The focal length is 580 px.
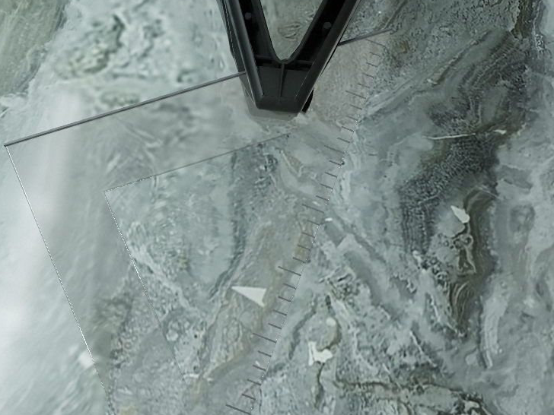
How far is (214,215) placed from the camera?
334 millimetres

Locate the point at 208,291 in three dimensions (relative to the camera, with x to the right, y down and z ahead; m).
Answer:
(-0.038, 0.047, 0.322)

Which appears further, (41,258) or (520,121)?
(520,121)

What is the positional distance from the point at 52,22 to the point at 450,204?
268mm

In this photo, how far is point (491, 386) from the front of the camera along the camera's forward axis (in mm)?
318

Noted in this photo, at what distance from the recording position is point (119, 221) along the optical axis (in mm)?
329

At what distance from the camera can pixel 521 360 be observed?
32.3 cm

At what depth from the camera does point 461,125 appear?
36.2cm

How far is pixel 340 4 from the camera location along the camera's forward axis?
0.188m

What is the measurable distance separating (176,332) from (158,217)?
6.5cm

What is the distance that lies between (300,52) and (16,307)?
22.4 cm

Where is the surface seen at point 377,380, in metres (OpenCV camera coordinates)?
(0.054, 0.094, 0.314)

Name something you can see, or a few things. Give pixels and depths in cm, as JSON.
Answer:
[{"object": "clear set square", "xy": [119, 151], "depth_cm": 17.2}]

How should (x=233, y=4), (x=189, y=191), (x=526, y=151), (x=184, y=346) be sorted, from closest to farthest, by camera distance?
(x=233, y=4), (x=184, y=346), (x=189, y=191), (x=526, y=151)

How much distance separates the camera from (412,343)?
32.1cm

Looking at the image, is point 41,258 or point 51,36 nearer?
point 41,258

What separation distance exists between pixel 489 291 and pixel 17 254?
10.48 inches

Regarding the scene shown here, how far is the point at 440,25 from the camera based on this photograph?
15.00 inches
